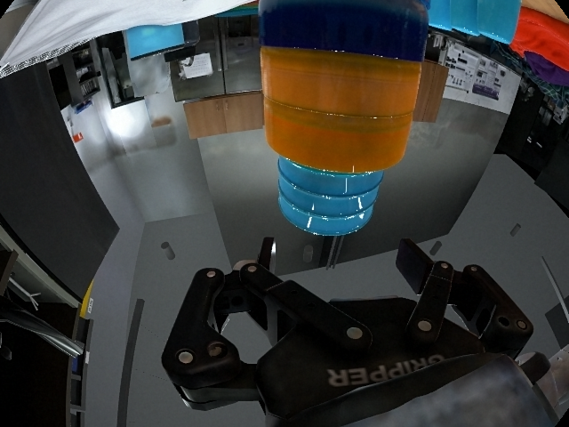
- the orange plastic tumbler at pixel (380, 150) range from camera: 10.2 cm
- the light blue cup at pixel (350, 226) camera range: 15.2 cm
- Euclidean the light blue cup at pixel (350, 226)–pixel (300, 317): 9.2 cm
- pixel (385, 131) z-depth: 9.5 cm
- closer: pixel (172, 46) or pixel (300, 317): pixel (300, 317)
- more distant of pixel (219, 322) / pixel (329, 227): pixel (329, 227)
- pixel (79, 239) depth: 67.8 cm
